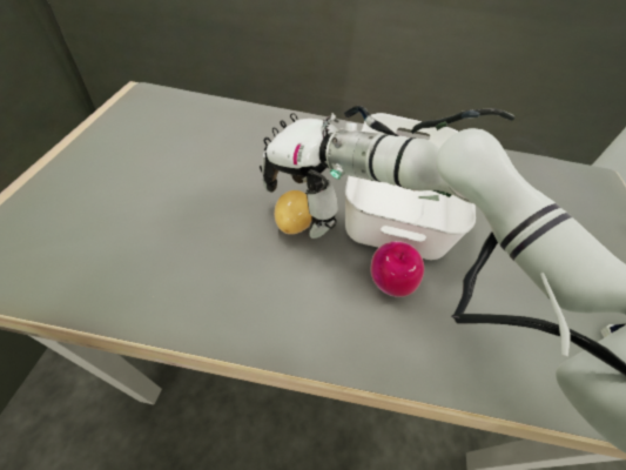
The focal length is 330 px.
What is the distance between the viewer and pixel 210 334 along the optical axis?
0.453 meters

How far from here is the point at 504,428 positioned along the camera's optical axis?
0.406m

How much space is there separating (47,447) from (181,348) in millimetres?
972

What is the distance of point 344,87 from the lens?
3.026ft

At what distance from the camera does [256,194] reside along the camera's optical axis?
0.619 metres

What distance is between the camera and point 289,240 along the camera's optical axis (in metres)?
0.556

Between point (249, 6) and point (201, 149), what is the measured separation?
41.5 cm

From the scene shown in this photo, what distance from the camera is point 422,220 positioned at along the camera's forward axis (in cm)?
59.5

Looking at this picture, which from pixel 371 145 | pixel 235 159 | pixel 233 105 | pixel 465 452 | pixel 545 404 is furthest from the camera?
pixel 465 452

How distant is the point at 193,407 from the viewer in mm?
1101

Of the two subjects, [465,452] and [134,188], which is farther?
[465,452]

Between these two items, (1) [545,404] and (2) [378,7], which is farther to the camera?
(2) [378,7]

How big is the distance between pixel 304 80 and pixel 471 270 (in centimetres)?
81.0

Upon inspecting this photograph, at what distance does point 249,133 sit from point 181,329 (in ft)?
1.474

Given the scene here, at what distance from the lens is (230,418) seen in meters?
1.082

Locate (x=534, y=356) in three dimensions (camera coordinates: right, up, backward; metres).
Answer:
(0.319, -0.174, -0.446)

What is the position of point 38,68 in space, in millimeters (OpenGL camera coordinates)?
(-776, 473, -990)
